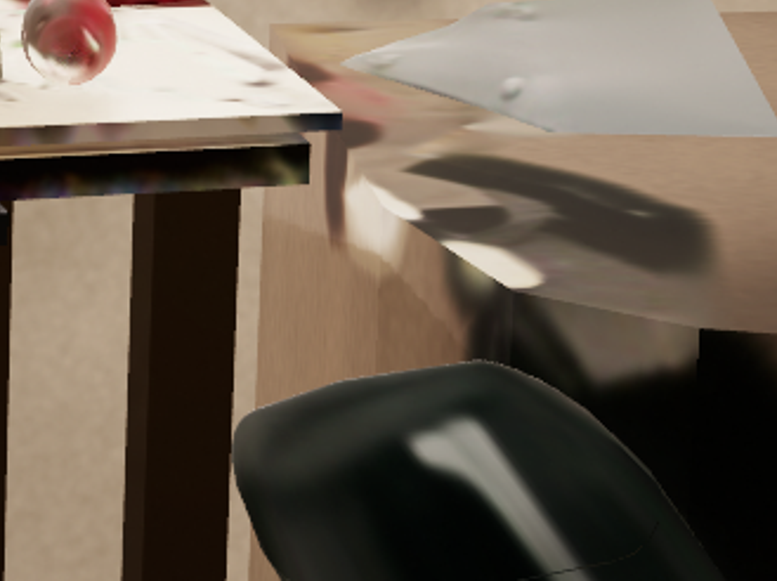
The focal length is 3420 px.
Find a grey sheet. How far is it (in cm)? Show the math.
Position in the image: (513, 48)
Opposite edges: (343, 62), (745, 62)
Size in pixels = 745 - 343 = 402 px
Actual size ≈ 20.0 cm
Distance from the camera = focal length * actual size / size in pixels = 3420 * 20.0 / 402 = 170.1 cm
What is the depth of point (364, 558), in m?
1.411
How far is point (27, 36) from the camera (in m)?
1.487
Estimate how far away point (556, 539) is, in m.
1.428
